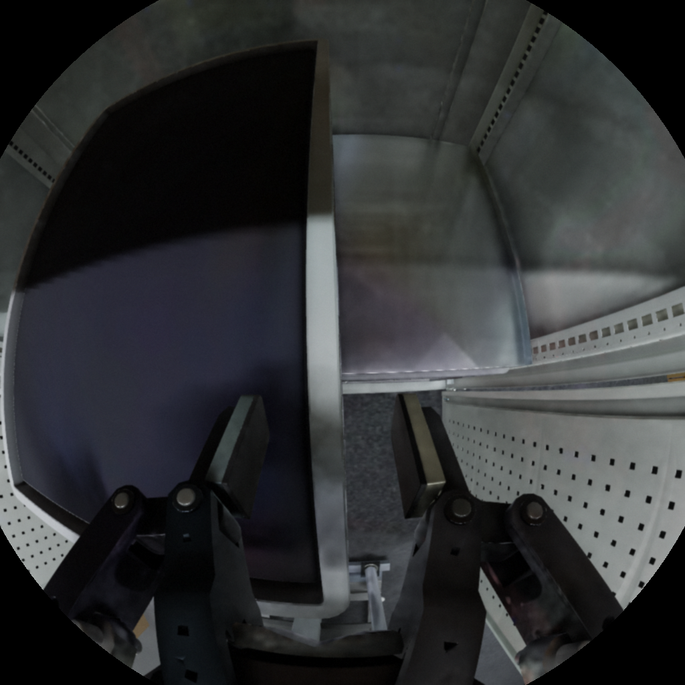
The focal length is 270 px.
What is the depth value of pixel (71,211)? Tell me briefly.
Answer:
It's 16.3 cm away.
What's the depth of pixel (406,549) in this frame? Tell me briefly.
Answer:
86.4 cm.
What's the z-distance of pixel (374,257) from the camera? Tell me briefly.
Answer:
About 47.5 cm.
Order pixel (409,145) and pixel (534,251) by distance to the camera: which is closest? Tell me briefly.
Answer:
It looks like pixel (534,251) is nearer.
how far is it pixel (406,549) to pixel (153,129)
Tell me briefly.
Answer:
~138.6 cm
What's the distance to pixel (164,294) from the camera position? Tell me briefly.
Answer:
That's 14.3 cm.
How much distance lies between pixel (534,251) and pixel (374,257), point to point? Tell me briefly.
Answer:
Best guess: 33.6 cm.
